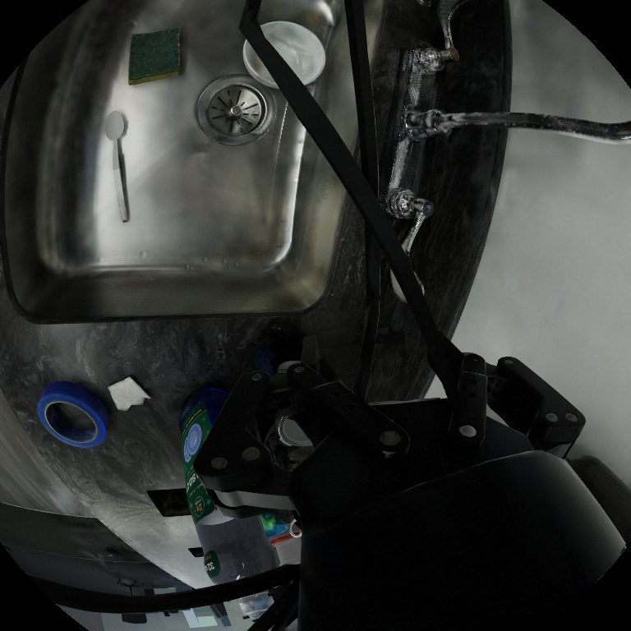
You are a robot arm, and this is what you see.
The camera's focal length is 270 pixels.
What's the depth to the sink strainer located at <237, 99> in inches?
11.8 in
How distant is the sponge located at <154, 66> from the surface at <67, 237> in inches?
10.9 in
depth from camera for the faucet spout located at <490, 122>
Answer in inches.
6.2 in
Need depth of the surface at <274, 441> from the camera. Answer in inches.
16.6 in
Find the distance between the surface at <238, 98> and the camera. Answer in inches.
11.8 in
